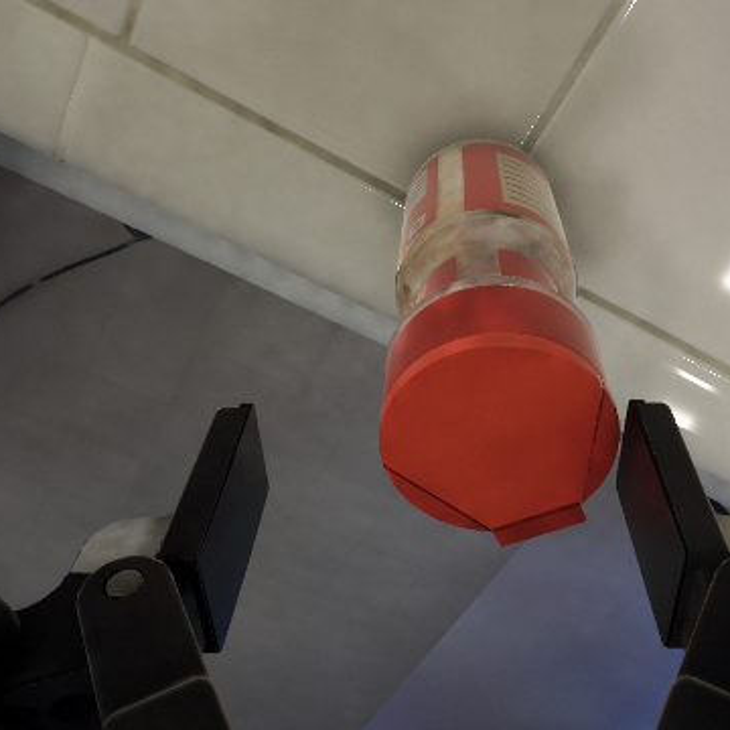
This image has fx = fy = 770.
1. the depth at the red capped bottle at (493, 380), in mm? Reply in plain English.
The camera is 132 millimeters from the red capped bottle at (493, 380).
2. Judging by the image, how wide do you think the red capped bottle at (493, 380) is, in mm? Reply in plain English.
roughly 40 millimeters
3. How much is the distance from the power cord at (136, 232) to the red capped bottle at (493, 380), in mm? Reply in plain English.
It comes to 561 millimeters.
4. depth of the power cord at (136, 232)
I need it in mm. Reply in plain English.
The camera is 619 millimeters from the power cord at (136, 232).
